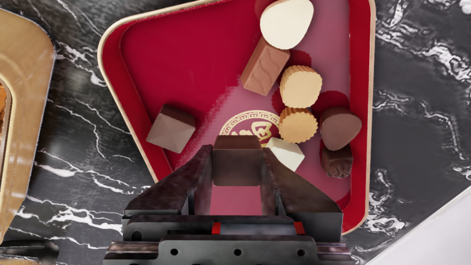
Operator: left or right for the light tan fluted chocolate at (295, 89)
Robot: right
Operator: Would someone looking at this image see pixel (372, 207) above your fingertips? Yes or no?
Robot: no
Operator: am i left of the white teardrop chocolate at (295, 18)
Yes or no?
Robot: yes
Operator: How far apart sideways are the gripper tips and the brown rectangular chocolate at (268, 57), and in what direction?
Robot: right 20 millimeters
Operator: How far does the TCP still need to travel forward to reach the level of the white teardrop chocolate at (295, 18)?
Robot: 28 millimeters
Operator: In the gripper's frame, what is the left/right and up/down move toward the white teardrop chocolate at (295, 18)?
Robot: right 35 millimeters and up 84 millimeters
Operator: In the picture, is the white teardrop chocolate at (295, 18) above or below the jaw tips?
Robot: above
